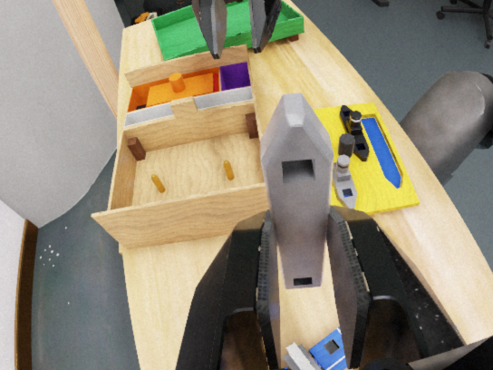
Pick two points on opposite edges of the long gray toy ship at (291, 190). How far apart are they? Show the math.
Real size ≈ 1.6 cm
Edges: (266, 193), (331, 187)
Size in the image = √((331 - 266)² + (193 - 187)²) = 65 px
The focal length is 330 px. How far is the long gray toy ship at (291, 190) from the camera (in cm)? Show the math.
Distance = focal length · real size / size in the image = 330 · 1.6 / 65 = 8.1 cm
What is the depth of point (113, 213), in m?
0.214
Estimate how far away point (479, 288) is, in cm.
22.0
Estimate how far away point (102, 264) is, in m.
0.994
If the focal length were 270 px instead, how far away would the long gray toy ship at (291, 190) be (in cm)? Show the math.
Distance = focal length · real size / size in the image = 270 · 1.6 / 65 = 6.6 cm
